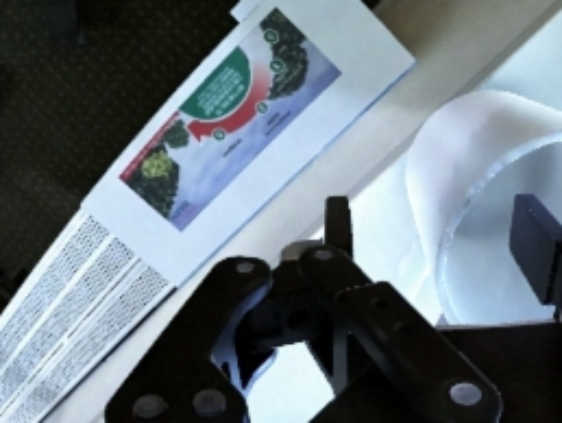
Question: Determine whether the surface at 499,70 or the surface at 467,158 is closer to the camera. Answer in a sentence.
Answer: Of the surface at 499,70 and the surface at 467,158, the camera is closer to the surface at 467,158.

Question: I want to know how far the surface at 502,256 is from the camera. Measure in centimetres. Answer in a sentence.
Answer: The camera is separated from the surface at 502,256 by 23.7 centimetres.

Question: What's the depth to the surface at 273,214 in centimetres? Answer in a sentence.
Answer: The surface at 273,214 appears at a camera distance of 41.6 centimetres.

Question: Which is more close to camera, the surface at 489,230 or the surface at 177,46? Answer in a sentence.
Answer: Of the surface at 489,230 and the surface at 177,46, nearest the camera position is the surface at 489,230.

